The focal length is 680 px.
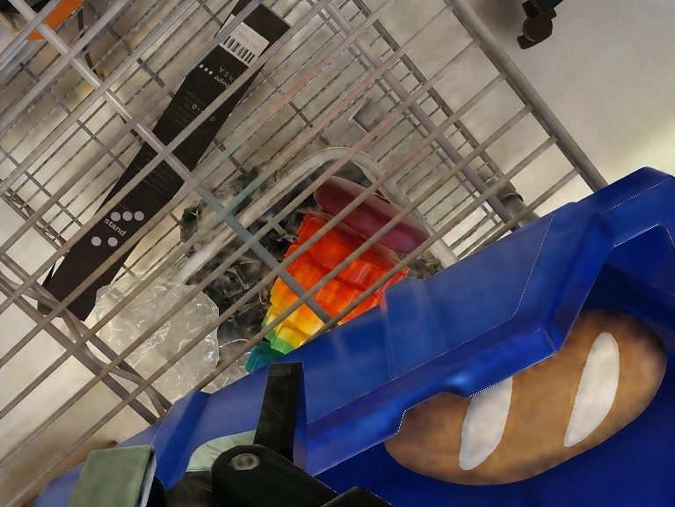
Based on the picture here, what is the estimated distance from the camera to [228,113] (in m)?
0.78

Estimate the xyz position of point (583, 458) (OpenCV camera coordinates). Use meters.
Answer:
(0.116, 0.096, 0.319)

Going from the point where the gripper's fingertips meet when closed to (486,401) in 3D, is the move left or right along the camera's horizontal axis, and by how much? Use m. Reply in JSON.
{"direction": "right", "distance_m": 0.031}

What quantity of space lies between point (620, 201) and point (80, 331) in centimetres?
28.5

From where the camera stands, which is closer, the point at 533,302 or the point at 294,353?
the point at 533,302

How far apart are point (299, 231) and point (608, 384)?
0.51 m

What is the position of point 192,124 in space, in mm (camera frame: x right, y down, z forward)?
(-69, -61, 319)

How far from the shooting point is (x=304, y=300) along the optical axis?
348 mm

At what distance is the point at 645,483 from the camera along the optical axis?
0.29 meters

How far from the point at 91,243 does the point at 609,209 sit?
0.70 m

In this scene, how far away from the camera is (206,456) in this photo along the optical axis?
0.12 meters

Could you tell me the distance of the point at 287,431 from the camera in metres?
0.12

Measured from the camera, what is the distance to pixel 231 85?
0.32 meters

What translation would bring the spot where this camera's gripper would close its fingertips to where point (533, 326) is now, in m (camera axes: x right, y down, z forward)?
(0.025, -0.006, 0.039)

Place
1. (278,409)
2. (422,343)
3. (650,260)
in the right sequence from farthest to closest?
1. (650,260)
2. (422,343)
3. (278,409)

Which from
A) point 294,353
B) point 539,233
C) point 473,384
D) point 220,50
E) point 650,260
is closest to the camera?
point 473,384

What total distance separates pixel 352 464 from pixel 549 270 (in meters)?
0.19

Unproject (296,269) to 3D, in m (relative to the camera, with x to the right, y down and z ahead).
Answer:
(-0.045, 0.018, 0.737)

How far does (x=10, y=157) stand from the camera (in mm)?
917

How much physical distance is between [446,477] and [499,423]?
41mm

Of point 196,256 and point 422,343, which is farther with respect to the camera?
point 196,256

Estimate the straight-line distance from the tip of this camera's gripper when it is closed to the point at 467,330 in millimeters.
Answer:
89

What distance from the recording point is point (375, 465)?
37.4 centimetres

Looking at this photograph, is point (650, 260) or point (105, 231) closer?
point (650, 260)

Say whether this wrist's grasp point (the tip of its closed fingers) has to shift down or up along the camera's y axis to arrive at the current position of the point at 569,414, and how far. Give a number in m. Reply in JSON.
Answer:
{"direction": "down", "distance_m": 0.041}

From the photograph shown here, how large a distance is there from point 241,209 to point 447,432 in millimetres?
643

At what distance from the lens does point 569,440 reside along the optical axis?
29.7 cm
